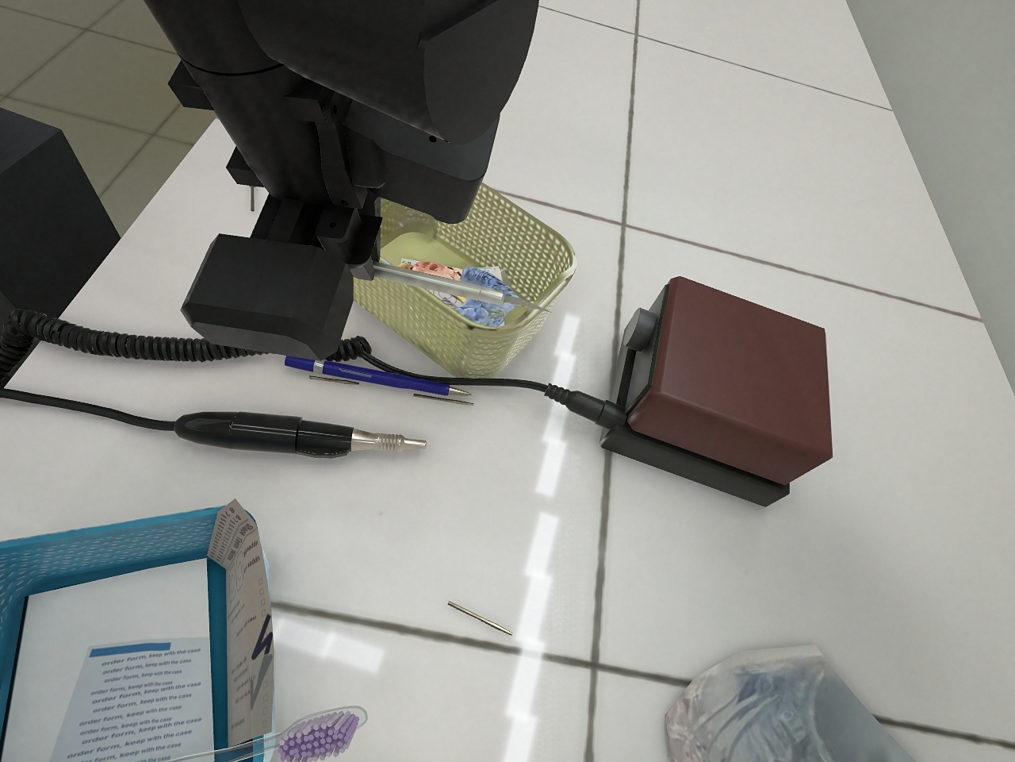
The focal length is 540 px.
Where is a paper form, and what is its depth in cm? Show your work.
Location: (246, 690)
Endpoints: (230, 502), (256, 737)
Size in the image = √((256 - 230)² + (737 - 502)²) = 236 px
Real size ≈ 11.4 cm
Depth = focal length · real size / size in the image = 540 · 11.4 / 236 = 26.1 cm
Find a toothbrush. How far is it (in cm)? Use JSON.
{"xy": [326, 737], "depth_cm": 23.6}
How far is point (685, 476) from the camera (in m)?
0.446
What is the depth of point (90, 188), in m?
0.577
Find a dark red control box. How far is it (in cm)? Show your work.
Location: (705, 421)
Endpoints: (619, 354), (831, 431)
Size in the image = √((831 - 619)² + (431 - 354)²) = 226 px
Real size ≈ 16.8 cm
Depth = focal length · real size / size in the image = 540 · 16.8 / 226 = 40.1 cm
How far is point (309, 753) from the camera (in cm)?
23.6
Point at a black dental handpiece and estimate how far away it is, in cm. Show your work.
Location: (289, 430)
Endpoints: (174, 424), (425, 448)
Size in the image = √((425 - 174)² + (448 - 424)²) = 252 px
Real size ≈ 17.1 cm
Depth = focal length · real size / size in the image = 540 · 17.1 / 252 = 36.6 cm
